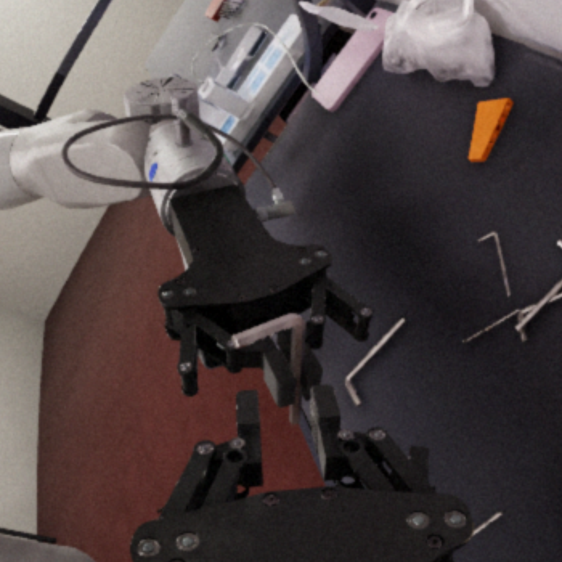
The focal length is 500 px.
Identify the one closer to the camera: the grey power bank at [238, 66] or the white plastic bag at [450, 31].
the white plastic bag
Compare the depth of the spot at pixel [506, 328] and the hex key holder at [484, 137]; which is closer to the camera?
the spot at pixel [506, 328]
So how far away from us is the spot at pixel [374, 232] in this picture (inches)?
around 18.5 inches
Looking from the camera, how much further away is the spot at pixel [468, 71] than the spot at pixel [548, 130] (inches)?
around 2.5 inches
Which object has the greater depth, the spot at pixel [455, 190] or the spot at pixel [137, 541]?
the spot at pixel [455, 190]
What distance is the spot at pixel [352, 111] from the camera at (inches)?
around 22.1 inches
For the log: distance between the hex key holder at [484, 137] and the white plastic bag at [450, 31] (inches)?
around 4.1 inches
